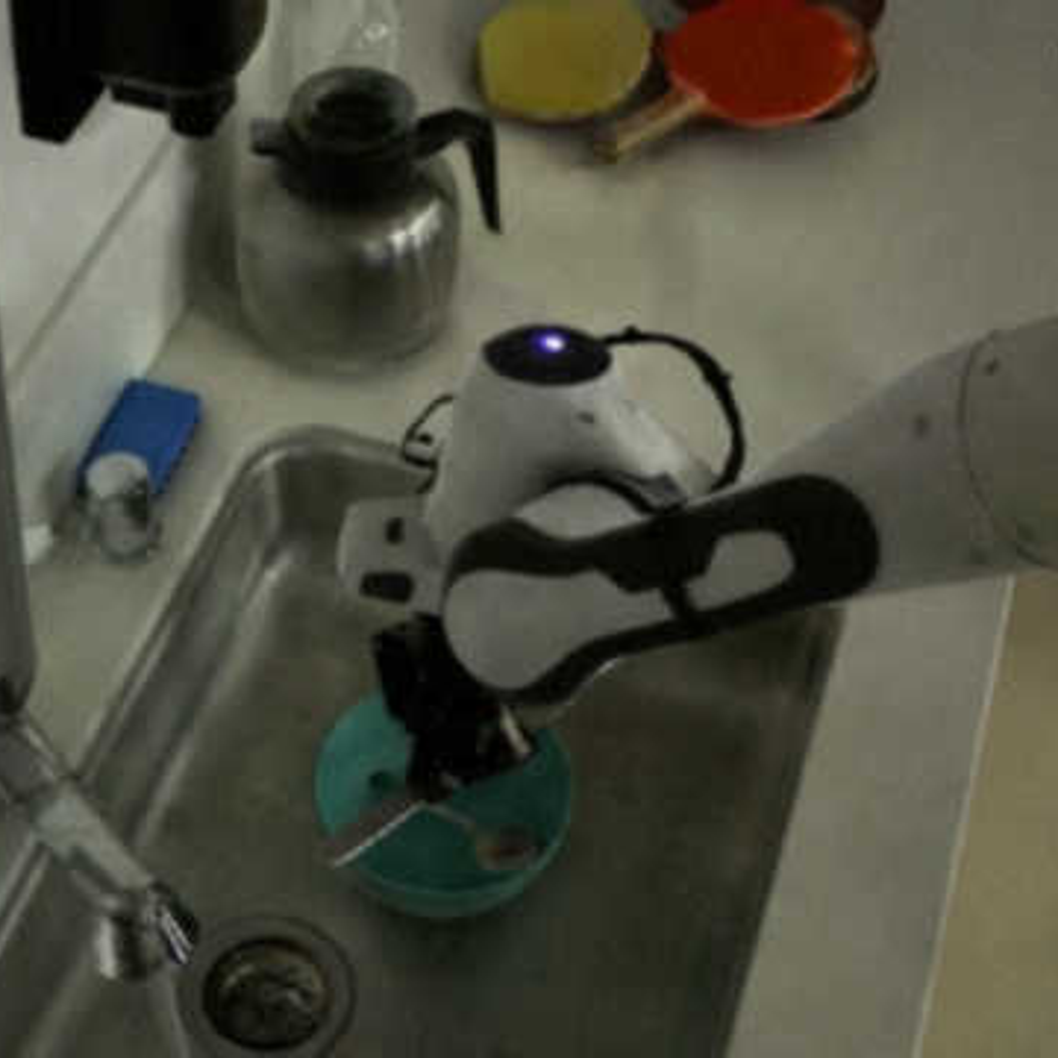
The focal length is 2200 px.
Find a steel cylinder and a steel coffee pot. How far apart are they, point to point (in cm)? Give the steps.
Steel cylinder: at (127, 506), depth ≈ 145.0 cm
Steel coffee pot: at (365, 236), depth ≈ 152.5 cm
Gap across the image ≈ 24.8 cm
Depth gap = 152.5 - 145.0 = 7.5 cm
Distance = sqrt(gap across the image^2 + depth gap^2) = sqrt(24.8^2 + 7.5^2) = 25.9 cm
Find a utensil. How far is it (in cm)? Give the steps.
Pixel: (389, 809)
Edges: (315, 861), (425, 792)
Apparent span = sqrt((425 - 315)^2 + (861 - 792)^2) = 130 px
Physical span ≈ 8.7 cm
Depth = focal length * physical span / apparent span = 2200 * 8.7 / 130 = 147.2 cm
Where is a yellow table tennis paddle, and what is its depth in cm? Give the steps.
Pixel: (577, 51)
Edges: (470, 64), (645, 64)
Apparent span = 645 - 470 = 175 px
Physical span ≈ 14.7 cm
Depth = focal length * physical span / apparent span = 2200 * 14.7 / 175 = 184.8 cm
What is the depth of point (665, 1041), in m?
1.387
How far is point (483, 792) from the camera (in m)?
1.515
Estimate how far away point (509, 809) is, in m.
1.502
